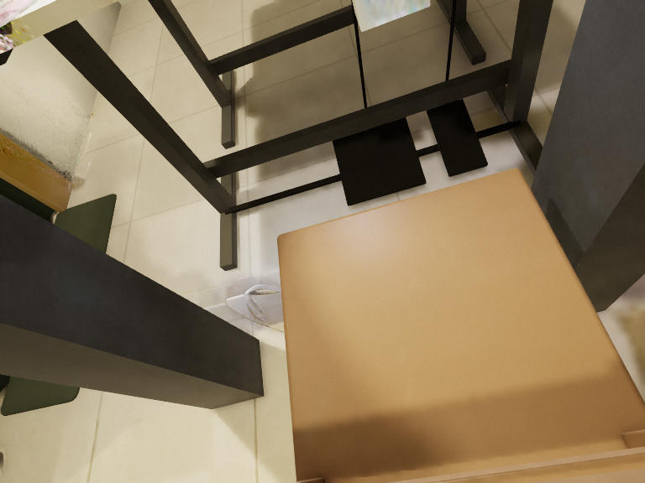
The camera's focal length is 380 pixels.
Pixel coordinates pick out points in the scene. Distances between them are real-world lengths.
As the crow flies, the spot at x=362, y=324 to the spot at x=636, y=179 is 0.314m.
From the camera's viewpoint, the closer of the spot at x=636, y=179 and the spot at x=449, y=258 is the spot at x=636, y=179.
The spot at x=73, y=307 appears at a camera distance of 0.467m.
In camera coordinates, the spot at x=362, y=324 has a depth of 0.459m.
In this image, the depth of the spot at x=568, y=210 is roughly 0.504m.
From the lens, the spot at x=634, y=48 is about 0.310m away.
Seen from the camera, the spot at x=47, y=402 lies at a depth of 1.075m.
